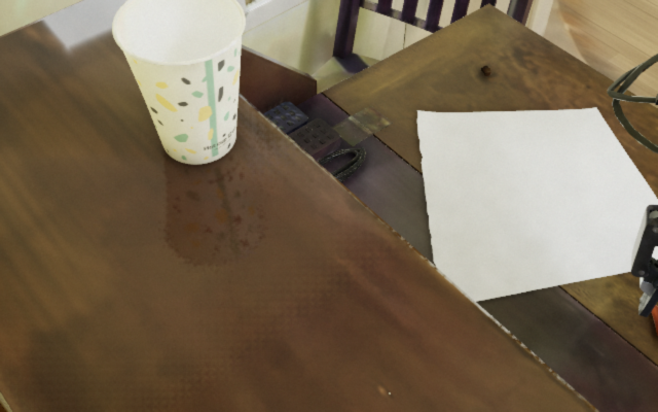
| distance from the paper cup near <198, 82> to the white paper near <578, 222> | 20.9 in |
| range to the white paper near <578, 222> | 34.6 in |
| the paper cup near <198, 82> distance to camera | 20.2 in |
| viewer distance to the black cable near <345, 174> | 35.8 in |
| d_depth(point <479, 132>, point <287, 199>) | 16.0 in |
